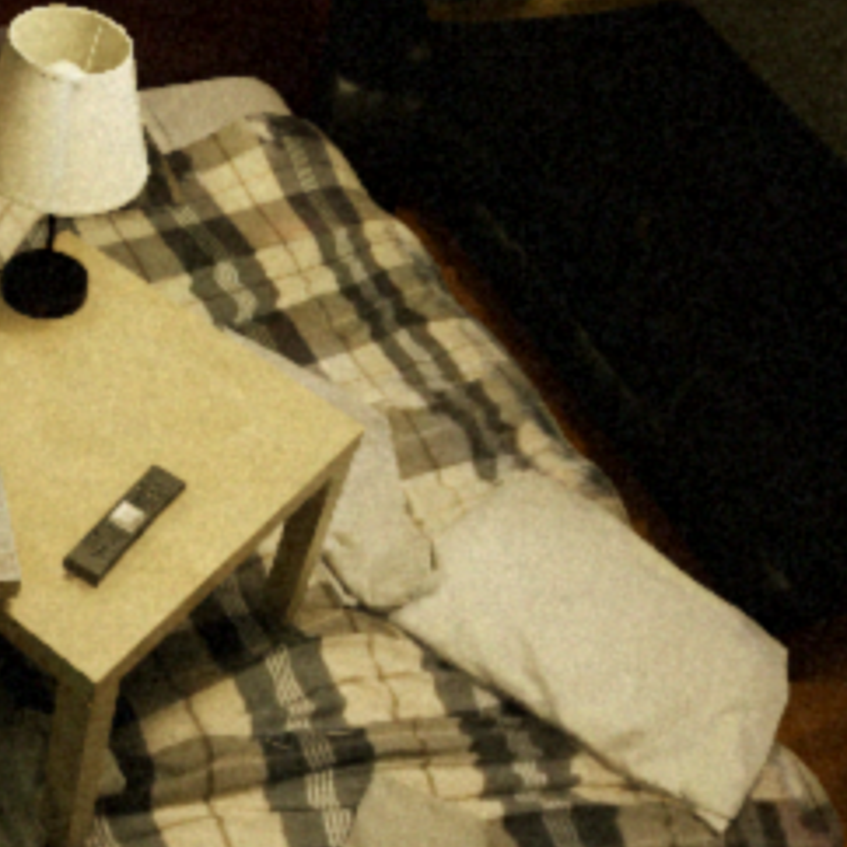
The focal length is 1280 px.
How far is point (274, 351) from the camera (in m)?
2.425
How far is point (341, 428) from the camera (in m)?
1.741
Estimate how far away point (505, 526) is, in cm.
210.6
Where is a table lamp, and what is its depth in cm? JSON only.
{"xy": [22, 141], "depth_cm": 151.2}
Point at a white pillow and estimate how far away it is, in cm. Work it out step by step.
Position in the image: (673, 687)
Edges: (441, 533), (772, 745)
Size in pixels = √((772 - 441)² + (745 - 533)²) = 393 px
Physical size ≈ 59.5 cm
Distance = focal length · physical size / size in pixels = 1280 · 59.5 / 393 = 193.8 cm
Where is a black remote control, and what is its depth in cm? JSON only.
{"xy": [110, 530], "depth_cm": 150.8}
